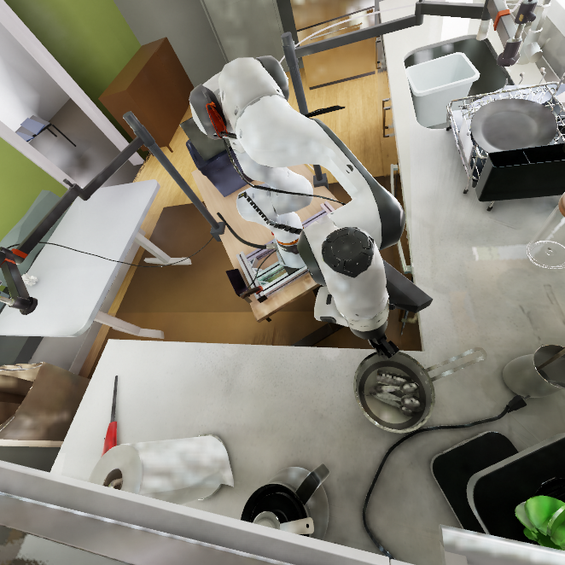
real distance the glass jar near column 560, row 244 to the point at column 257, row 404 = 0.890 m.
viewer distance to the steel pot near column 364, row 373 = 0.715 m.
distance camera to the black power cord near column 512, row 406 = 0.559 m.
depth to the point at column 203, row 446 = 0.683 m.
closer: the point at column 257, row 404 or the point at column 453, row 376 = The point at column 453, row 376.
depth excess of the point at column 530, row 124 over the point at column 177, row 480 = 0.197 m.
